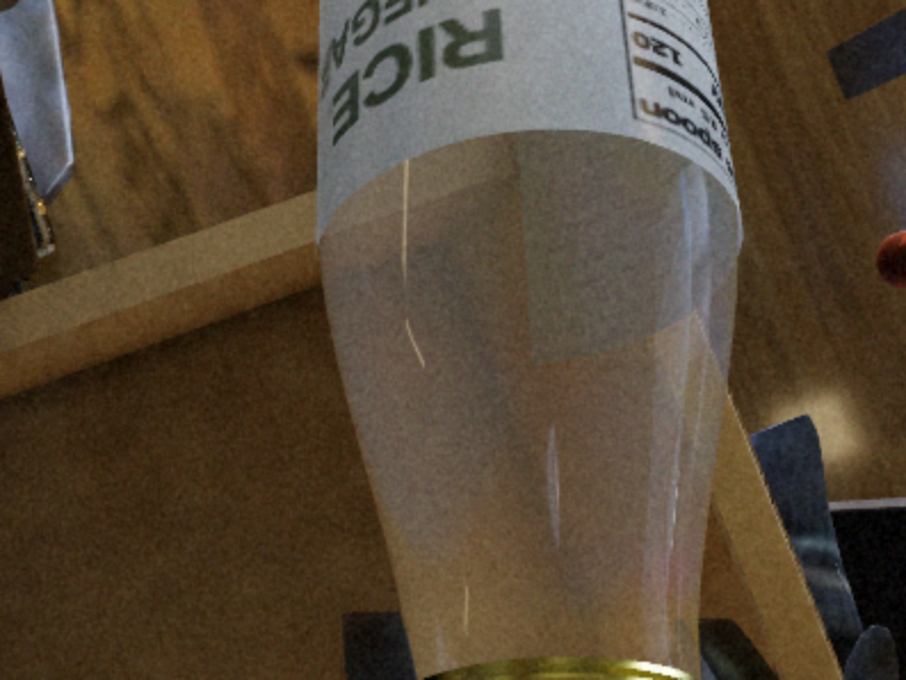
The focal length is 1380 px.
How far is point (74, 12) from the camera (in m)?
1.183
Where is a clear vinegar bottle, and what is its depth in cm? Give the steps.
Position in the image: (585, 158)
Edges: (321, 276), (736, 276)
Apparent span = 736 - 321 = 415 px
Physical span ≈ 5.0 cm
Distance = focal length * physical span / apparent span = 1380 * 5.0 / 415 = 16.6 cm
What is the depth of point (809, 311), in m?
1.216
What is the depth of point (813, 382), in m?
1.210
